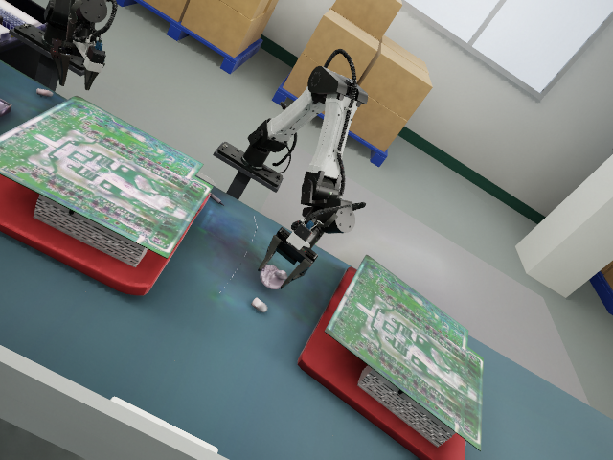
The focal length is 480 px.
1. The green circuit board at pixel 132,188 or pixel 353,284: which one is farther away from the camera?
The farther one is pixel 353,284.
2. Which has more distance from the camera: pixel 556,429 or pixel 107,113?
That's pixel 556,429.
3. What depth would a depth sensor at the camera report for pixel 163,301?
Somewhere near 0.870 m.
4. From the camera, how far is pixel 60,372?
0.679 m or so.
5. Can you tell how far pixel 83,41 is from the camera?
About 1.096 m.
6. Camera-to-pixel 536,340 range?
Roughly 2.184 m.
